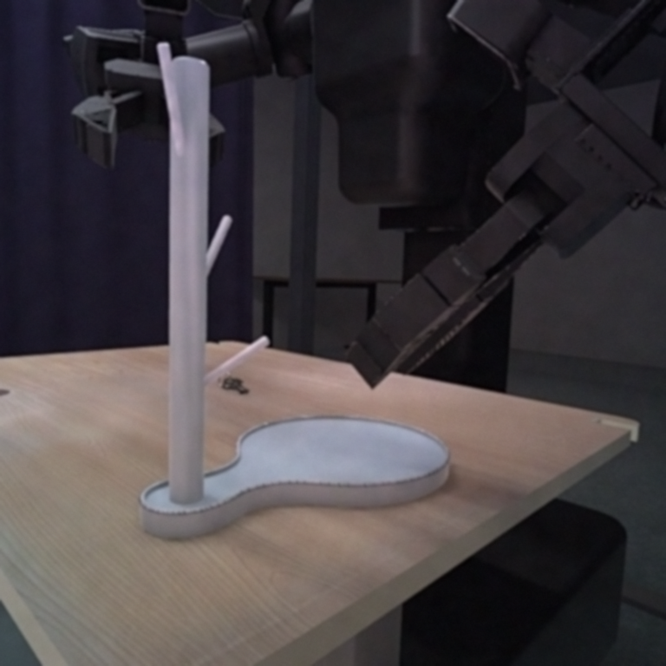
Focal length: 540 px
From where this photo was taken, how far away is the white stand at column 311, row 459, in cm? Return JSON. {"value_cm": 40.4}
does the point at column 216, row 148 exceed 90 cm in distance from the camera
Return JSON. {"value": false}
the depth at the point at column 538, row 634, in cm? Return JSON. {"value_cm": 71.8}
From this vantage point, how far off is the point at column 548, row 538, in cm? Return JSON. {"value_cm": 95.3}
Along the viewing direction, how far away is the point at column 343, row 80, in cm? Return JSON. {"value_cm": 81.3}
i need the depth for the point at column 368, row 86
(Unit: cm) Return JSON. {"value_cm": 78.7}
